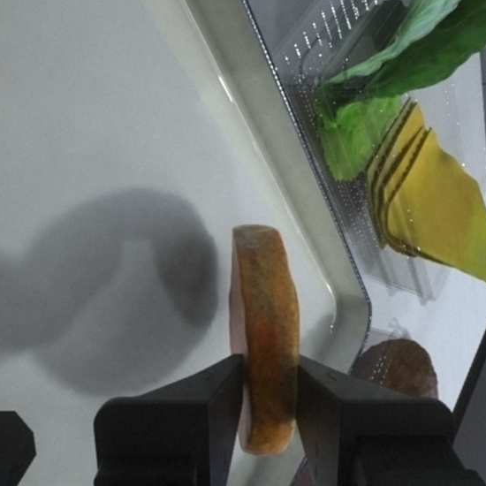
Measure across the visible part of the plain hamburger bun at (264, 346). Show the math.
Physical span: about 9.0 cm
Edges: (264, 225), (264, 455)
Apparent span = 455 - 225 = 230 px
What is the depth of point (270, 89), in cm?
23.7
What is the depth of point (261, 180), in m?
0.280
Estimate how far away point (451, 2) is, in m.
0.213
